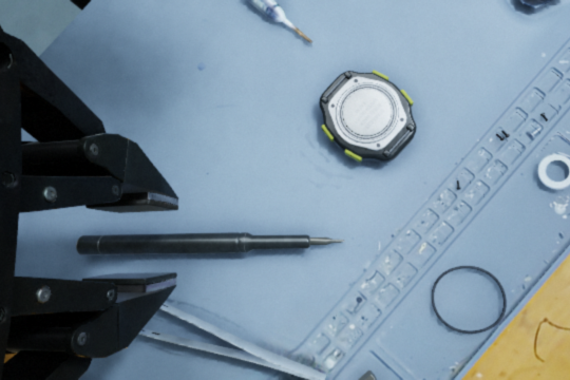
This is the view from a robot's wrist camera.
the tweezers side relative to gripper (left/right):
right
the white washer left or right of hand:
right
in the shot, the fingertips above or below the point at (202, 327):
above
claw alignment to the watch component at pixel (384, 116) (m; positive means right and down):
(+0.103, -0.060)
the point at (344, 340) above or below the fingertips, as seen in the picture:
below
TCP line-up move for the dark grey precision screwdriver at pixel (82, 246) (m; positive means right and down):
(-0.049, +0.003)
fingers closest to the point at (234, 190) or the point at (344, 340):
point at (234, 190)
